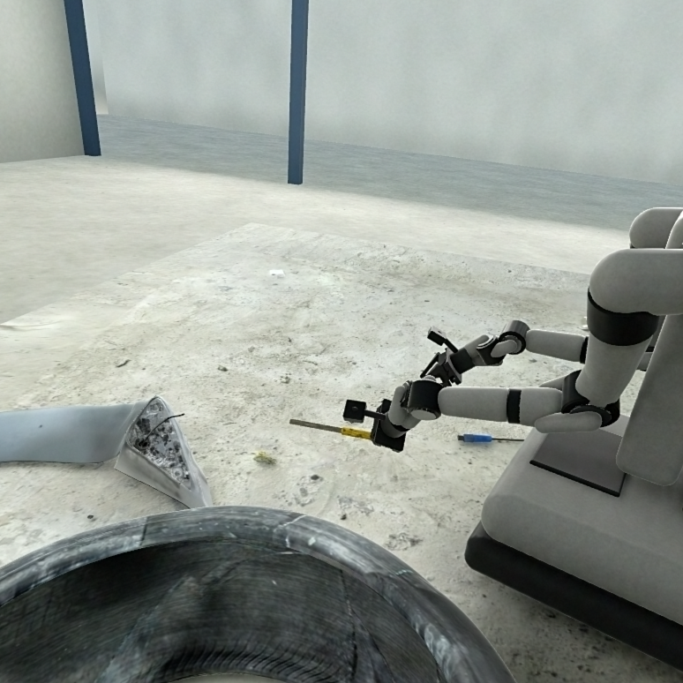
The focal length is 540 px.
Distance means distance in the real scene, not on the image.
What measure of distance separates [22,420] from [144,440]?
32.5 centimetres

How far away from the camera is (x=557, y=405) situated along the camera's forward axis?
875 mm

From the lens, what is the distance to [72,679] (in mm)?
693

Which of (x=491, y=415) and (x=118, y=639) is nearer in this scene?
(x=118, y=639)

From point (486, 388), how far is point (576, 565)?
1.041 ft

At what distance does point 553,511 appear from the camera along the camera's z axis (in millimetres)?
800

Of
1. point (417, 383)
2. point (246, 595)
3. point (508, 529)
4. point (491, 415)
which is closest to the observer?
point (246, 595)

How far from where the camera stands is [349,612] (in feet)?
2.353

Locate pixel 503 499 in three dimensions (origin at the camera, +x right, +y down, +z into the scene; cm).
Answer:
(25.5, 24.9, 82.8)

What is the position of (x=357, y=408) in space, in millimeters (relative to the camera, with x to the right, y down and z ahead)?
(35, 138, 1100)

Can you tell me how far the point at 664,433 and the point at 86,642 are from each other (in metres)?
0.856

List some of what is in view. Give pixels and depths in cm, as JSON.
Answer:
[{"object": "black tire", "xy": [421, 668], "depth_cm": 65.2}]

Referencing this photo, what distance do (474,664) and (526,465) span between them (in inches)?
18.35

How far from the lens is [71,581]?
0.657 meters

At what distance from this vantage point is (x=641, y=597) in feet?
2.362

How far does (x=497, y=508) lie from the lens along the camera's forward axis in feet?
2.702

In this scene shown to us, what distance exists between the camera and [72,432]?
46.49 inches

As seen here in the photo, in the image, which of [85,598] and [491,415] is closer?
[85,598]
